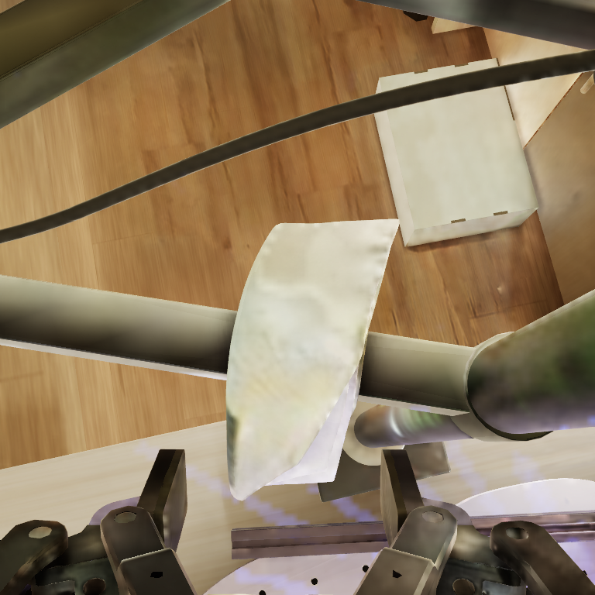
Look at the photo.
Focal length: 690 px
Estimate the extra distance from the camera to the spot at (51, 445) compared with the cloth seen at (291, 313).
a: 54.6in
b: 87.2in
Answer: a
Is the gap between the camera and the spot at (261, 503) smaller than 40in?
a: No
b: Yes
Answer: b
Tell which is farther away: the spot at (335, 469) or the spot at (215, 557).
a: the spot at (335, 469)
b: the spot at (215, 557)
Answer: b
Tell me if the spot at (488, 22) is nearer to the camera than 20in.
a: No
b: Yes
Answer: b
What's nearer the camera in this picture, the spot at (78, 541) or the spot at (197, 495)?
a: the spot at (78, 541)
b: the spot at (197, 495)
Answer: a
Estimate the distance that separates the cloth seen at (291, 313) and the spot at (51, 445).
a: 60.5in
b: 91.0in
Answer: a
